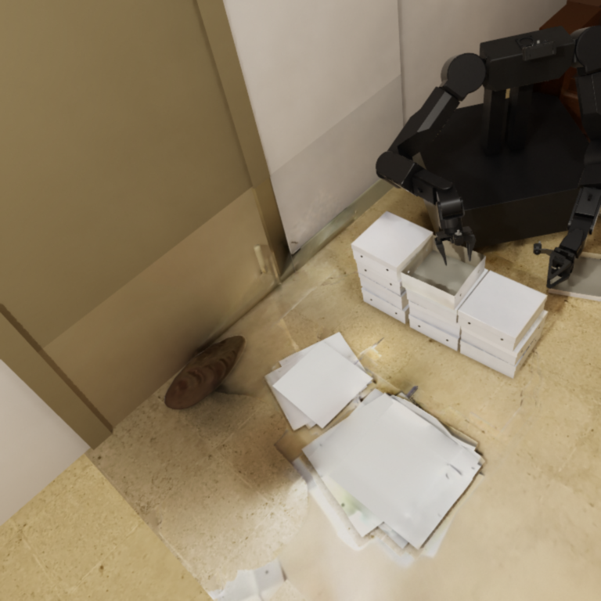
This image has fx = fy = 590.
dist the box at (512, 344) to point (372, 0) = 1.2 m
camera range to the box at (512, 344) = 1.8 m
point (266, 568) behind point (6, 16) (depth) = 0.5 m
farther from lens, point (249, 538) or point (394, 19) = point (394, 19)
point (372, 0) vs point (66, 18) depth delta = 0.7 m
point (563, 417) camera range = 1.8 m
